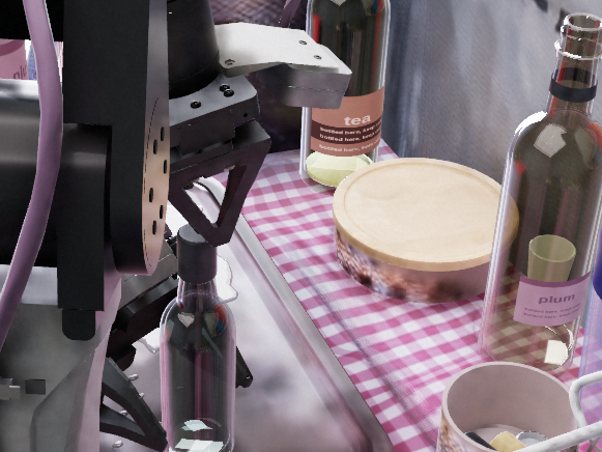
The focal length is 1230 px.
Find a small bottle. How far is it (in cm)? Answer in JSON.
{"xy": [206, 402], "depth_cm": 78.7}
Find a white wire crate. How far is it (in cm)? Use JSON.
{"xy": [578, 415], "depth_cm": 71.6}
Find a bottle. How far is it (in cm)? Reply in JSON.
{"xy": [514, 316], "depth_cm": 89.5}
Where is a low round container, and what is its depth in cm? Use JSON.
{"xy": [440, 283], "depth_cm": 98.7}
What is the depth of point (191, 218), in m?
0.689
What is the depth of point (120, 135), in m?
0.378
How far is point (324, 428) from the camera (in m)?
0.864
